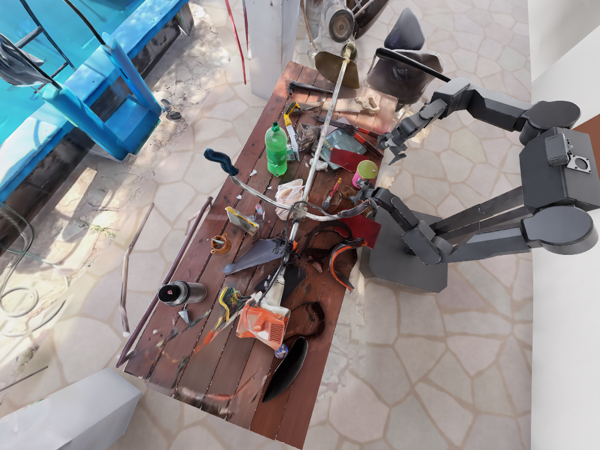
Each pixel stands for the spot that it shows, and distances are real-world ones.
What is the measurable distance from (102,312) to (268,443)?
58.98 inches

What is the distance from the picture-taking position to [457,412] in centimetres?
157.7

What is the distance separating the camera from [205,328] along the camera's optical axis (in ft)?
3.069

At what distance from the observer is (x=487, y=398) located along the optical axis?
5.309 ft

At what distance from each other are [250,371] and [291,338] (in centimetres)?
21.1

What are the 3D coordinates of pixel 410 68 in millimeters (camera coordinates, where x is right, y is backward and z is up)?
(728, -1417, 1030)

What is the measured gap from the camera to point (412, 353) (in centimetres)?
166.9

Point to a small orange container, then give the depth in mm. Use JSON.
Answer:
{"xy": [219, 250], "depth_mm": 984}

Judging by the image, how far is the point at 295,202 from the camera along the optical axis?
983mm

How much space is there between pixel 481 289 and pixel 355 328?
3.827 feet

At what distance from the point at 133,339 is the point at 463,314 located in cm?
222.7

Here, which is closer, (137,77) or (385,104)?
(385,104)

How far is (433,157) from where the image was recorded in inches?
90.16

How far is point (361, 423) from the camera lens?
1.512 metres

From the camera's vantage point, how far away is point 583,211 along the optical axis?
0.584 metres

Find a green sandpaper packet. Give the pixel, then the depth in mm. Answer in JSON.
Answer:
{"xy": [337, 139], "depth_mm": 1266}

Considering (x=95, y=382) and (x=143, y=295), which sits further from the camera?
(x=143, y=295)

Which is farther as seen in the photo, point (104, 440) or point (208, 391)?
point (104, 440)

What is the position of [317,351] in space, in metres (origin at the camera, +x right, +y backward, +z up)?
(0.076, -0.941, -0.556)
